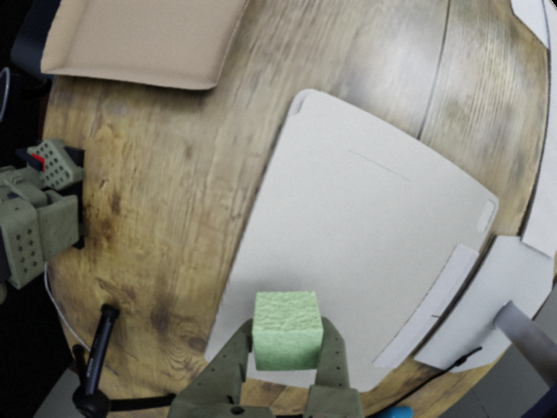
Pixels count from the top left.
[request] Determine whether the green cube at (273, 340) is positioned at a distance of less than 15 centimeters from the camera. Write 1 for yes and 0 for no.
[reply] 1
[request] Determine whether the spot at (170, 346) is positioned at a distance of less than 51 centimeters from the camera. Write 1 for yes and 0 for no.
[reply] 1
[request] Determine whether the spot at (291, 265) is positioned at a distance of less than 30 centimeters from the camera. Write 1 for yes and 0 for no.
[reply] 1
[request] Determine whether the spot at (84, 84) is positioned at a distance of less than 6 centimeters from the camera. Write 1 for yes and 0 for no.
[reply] 0
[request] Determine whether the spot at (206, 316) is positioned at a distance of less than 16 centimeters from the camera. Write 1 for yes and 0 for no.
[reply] 0
